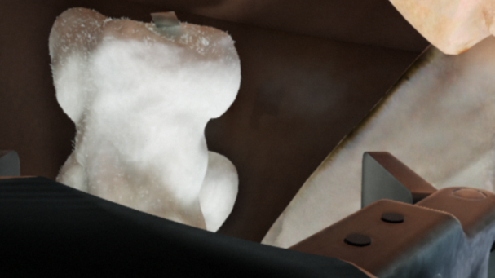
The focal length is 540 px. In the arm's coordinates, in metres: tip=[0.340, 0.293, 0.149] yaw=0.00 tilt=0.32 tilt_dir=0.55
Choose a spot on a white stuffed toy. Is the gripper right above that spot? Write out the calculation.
White stuffed toy: at (148, 92)
Where the gripper would land: (143, 149)
Gap right in the image ≈ 0.002 m
Gap up in the image ≈ 0.028 m
Image right, in the arm's axes = (cos(yaw), sin(yaw)) = (cos(0.00), sin(0.00)) = (1.000, 0.000)
Image up, in the arm's axes = (-sin(yaw), cos(yaw)) = (0.000, 1.000)
Move = gap right × image right + gap up × image up = 0.002 × (1.000, 0.000) + 0.028 × (0.000, 1.000) = (0.002, 0.028) m
Target = tip + move = (0.340, 0.293) + (0.002, 0.028) = (0.342, 0.321) m
Distance to move = √(0.002² + 0.028²) = 0.028 m
Lined up (within 0.02 m)? 0.028 ≥ 0.02, so no
